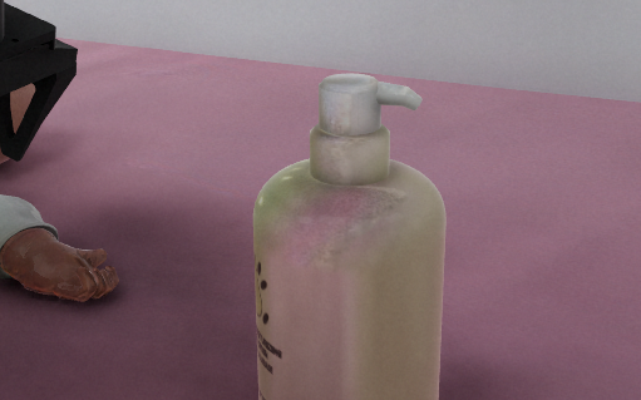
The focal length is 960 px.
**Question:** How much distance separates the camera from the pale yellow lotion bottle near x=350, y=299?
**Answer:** 37.2cm.

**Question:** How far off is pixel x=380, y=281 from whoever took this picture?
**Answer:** 37.1cm.

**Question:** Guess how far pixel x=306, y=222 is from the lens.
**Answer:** 36.9cm.

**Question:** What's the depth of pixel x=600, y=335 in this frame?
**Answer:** 54.2cm.

